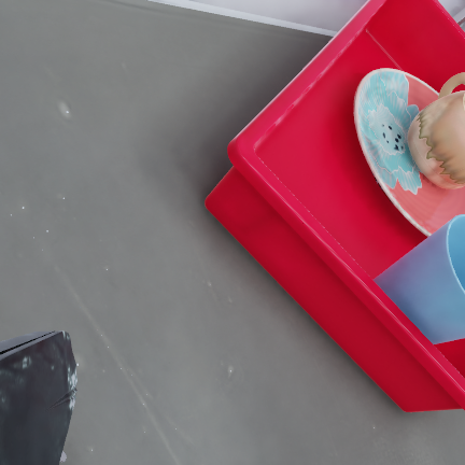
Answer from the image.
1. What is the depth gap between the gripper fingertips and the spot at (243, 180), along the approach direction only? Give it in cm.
33.3 cm.
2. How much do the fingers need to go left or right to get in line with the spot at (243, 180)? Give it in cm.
Left by 2.4 cm.
